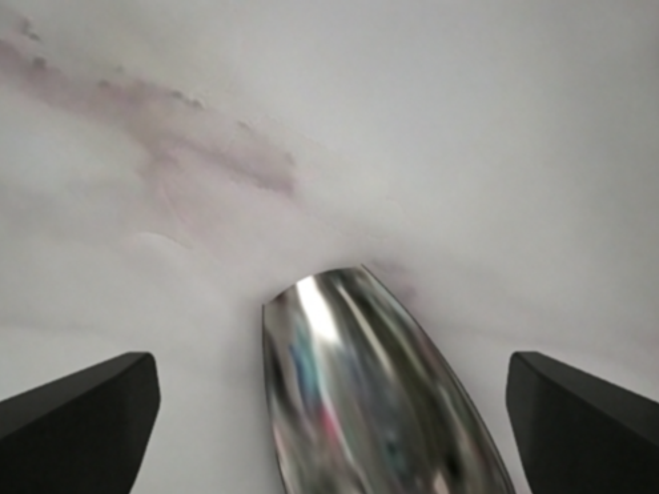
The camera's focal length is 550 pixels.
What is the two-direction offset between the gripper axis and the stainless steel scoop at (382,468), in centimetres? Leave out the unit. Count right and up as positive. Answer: [2.1, -13.7]
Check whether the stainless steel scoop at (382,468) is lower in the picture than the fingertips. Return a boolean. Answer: true
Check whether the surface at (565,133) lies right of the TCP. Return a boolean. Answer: true
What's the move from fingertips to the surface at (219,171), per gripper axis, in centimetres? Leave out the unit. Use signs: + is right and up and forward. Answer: [-6.8, 0.8, 22.2]
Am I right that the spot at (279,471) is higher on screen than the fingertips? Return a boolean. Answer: false
